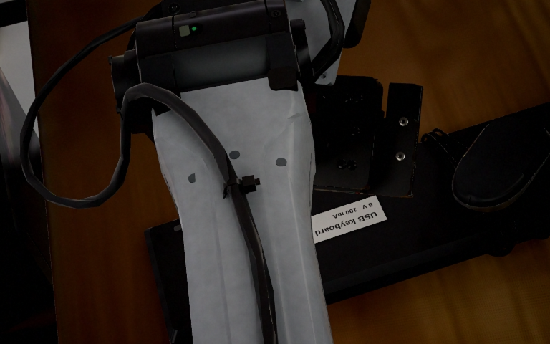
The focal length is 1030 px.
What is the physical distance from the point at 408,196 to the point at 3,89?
102.7 centimetres

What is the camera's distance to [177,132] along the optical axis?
1.323 ft

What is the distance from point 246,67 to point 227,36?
16 millimetres

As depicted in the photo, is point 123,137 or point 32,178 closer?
point 123,137

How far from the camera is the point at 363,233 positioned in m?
0.86

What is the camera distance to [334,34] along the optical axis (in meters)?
0.55

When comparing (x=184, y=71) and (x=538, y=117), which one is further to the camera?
(x=538, y=117)

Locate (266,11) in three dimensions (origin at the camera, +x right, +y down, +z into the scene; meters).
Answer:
(-0.004, -0.068, 0.440)

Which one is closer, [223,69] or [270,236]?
[270,236]

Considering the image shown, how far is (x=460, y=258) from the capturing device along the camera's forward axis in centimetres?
84.2

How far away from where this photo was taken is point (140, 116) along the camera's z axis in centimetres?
44.9

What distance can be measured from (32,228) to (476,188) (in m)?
0.75

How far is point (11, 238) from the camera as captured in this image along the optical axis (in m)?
1.27

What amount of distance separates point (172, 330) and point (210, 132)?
1.532 feet

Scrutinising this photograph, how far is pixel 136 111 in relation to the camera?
44.7cm

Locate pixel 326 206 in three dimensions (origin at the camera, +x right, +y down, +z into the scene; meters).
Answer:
(0.045, 0.029, 0.887)

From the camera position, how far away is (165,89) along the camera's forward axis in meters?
0.40
